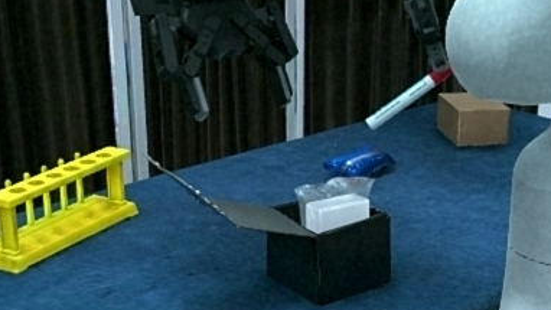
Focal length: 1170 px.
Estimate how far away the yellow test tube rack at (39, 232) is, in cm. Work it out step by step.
True span ≈ 9.3 cm
Edges: (37, 176), (65, 247)
Apparent span = √((65 - 37)² + (247 - 176)²) = 76 px
Distance = focal length · true span / apparent span = 1170 · 9.3 / 76 = 143.2 cm
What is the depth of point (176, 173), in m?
1.711
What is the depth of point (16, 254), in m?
1.358
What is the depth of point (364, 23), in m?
2.298
